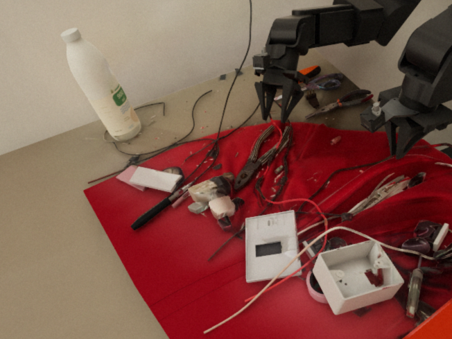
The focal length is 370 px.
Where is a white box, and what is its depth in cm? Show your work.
Pixel: (346, 294)
Edge pixels: (320, 286), (392, 264)
Size in the image = √((392 − 320)² + (286 − 264)²) = 75 px
True size ≈ 10.7 cm
Depth = focal length × true size ÷ size in the image = 370 × 10.7 ÷ 75 = 52.8 cm
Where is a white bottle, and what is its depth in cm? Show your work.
Pixel: (78, 57)
Edge pixels: (86, 97), (117, 80)
Size in the image = √((117 − 86)² + (97 − 80)²) = 35 px
True size ≈ 8.6 cm
Depth = focal length × true size ÷ size in the image = 370 × 8.6 ÷ 35 = 90.9 cm
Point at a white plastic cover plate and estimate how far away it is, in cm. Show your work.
Pixel: (279, 223)
Edge pixels: (245, 249), (298, 243)
Size in the image = √((298 − 245)² + (249 − 243)²) = 53 px
True size ≈ 9.1 cm
Depth = focal length × true size ÷ size in the image = 370 × 9.1 ÷ 53 = 63.5 cm
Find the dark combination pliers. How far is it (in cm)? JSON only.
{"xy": [246, 176], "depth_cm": 77.2}
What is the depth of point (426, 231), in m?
0.581
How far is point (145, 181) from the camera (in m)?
0.810
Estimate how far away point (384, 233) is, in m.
0.616
